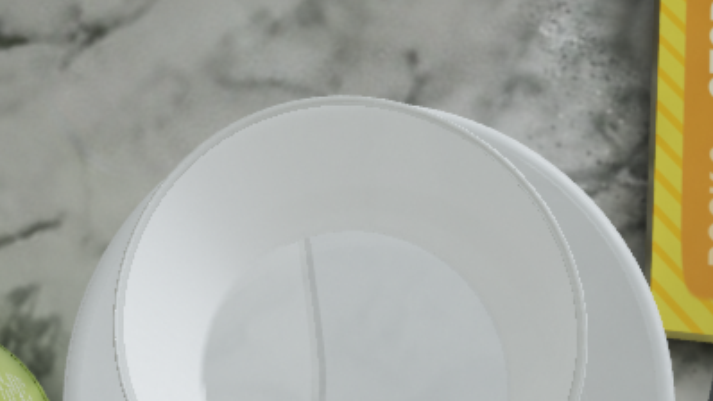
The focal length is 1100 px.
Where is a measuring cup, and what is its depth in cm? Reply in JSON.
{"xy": [228, 369], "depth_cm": 15.4}
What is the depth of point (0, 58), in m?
0.320
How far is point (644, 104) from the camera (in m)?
0.310
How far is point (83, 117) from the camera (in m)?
0.314
